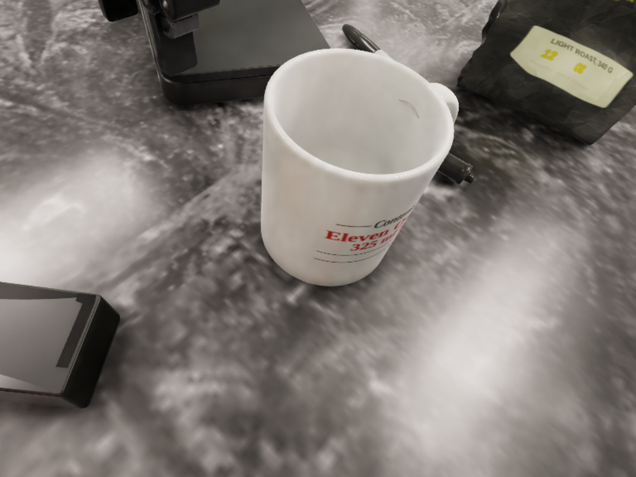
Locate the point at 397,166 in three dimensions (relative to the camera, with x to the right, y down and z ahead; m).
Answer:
(0.044, -0.040, 0.216)

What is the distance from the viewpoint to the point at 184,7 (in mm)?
184

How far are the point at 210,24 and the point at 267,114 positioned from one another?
0.189 meters

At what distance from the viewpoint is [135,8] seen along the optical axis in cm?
26.1

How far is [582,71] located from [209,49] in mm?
280

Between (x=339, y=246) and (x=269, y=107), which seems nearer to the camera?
(x=269, y=107)

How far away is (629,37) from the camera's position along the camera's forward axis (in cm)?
27.0

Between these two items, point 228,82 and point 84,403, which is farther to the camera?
point 228,82

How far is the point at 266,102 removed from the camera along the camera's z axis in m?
0.155

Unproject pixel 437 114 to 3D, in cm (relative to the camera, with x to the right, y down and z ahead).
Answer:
(5.4, -5.6, 17.5)

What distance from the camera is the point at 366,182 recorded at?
0.468ft

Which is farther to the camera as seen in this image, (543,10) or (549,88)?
(549,88)

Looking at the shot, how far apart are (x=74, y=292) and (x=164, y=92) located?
164mm

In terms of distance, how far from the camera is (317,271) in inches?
8.11

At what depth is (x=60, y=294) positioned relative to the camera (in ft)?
0.556

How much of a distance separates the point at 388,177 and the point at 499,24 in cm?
22.6

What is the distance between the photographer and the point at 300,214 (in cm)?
17.1

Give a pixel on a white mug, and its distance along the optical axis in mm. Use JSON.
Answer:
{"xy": [340, 132], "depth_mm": 223}
